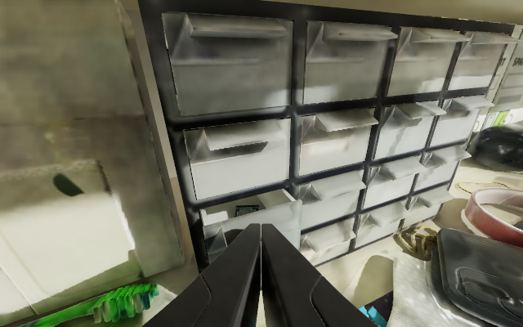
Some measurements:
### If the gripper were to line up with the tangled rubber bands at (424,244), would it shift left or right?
right

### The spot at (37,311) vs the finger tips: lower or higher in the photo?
Lower

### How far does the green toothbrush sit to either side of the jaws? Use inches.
2.6 left

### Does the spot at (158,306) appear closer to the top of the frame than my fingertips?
No

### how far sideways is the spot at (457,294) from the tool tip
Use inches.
4.2 right

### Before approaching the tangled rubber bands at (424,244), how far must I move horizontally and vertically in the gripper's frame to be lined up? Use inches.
4.8 right / 1.9 down

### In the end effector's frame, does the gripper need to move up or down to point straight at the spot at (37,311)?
down

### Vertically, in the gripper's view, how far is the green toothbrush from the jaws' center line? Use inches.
2.2 down

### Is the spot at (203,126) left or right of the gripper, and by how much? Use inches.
0.9 left

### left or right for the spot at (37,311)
left

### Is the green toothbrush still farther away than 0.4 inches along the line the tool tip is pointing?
Yes

